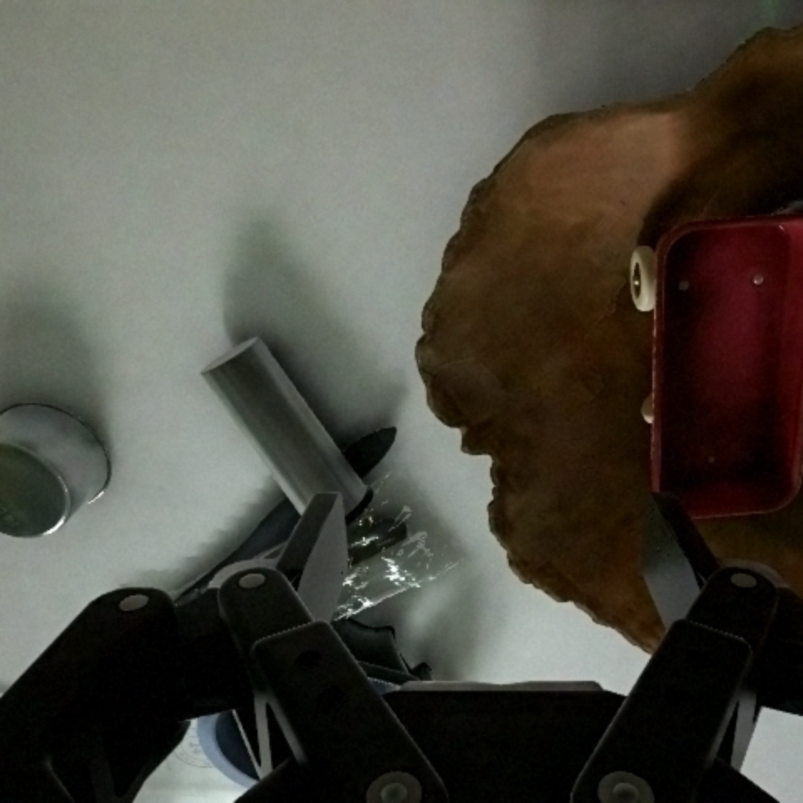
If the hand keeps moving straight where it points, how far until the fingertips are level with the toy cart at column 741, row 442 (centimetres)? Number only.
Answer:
7.2
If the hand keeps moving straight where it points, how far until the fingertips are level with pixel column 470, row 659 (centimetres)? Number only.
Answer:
14.5
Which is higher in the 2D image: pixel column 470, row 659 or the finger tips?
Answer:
the finger tips
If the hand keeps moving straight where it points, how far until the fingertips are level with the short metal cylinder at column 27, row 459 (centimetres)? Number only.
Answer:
10.2
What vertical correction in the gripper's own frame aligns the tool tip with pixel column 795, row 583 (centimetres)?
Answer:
down by 7.6
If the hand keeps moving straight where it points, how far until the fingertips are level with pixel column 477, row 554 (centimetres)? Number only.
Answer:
13.4
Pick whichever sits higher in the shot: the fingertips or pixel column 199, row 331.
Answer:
pixel column 199, row 331
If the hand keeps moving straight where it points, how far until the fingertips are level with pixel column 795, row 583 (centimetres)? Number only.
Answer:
8.6
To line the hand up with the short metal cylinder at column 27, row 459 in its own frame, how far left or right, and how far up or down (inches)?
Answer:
left by 7.4, down by 1.1
